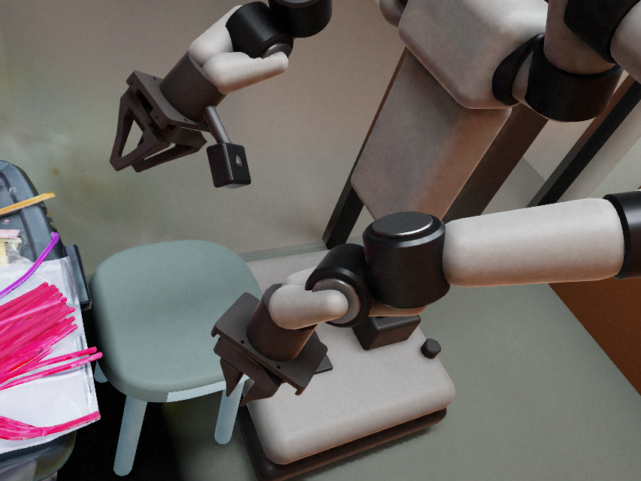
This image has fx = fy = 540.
The z-distance from the camera to the thin purple rod at (53, 237) is 78.4 cm.
Between the surface at (264, 266) and the pink pipe cleaner petal at (1, 427), the one lying at greater depth is the surface at (264, 266).
Seen from the camera, of the surface at (210, 296) and the surface at (397, 421) the further one is the surface at (397, 421).
